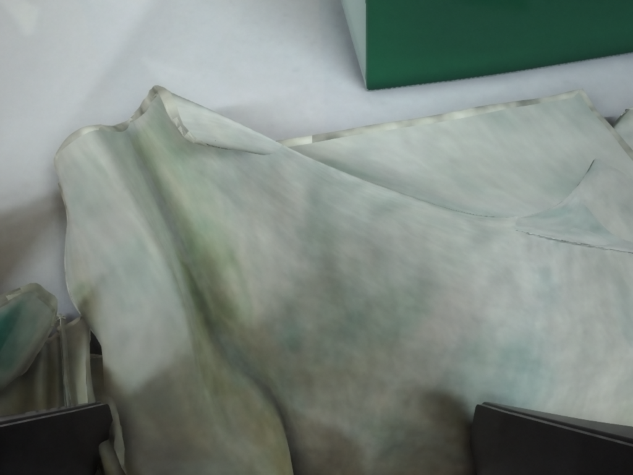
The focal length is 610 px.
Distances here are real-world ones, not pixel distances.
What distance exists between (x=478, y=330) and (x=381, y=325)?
22 mm

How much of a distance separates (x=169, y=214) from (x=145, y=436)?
67 mm

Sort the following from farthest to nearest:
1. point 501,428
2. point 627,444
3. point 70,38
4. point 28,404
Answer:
1. point 70,38
2. point 28,404
3. point 501,428
4. point 627,444

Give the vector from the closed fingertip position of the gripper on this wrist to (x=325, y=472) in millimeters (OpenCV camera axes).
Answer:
(7, 15, 11)

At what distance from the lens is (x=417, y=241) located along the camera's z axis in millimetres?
143

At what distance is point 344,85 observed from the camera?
0.213 metres

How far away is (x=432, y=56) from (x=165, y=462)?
0.147 m

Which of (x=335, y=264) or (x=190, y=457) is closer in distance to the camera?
(x=190, y=457)

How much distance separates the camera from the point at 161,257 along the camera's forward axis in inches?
5.93

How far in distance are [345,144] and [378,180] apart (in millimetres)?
15

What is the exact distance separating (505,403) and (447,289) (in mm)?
27

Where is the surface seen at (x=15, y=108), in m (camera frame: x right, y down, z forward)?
(-0.105, -0.045, 0.213)

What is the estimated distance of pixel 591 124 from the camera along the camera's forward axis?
0.183 m

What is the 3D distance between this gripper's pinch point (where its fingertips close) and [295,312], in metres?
0.033

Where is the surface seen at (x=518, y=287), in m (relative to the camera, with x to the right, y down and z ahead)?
(0.047, 0.011, 0.141)

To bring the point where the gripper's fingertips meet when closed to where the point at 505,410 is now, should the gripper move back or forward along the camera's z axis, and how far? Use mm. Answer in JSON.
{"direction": "back", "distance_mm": 19}

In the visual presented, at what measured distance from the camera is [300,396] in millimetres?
144

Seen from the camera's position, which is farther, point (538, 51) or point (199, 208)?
point (538, 51)

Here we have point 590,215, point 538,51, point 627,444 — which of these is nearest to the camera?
point 627,444

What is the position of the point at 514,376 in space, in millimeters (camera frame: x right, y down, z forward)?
(42, 30, 131)

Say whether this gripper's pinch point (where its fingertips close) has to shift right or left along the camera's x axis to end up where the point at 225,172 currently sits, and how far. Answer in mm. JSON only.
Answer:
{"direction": "left", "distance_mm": 19}

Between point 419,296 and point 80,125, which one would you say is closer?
point 419,296

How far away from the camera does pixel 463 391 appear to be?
0.430ft

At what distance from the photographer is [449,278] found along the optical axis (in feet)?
0.461

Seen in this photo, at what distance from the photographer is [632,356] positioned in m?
0.135

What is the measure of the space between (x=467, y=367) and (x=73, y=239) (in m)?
0.106

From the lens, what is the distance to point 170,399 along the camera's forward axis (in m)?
0.131
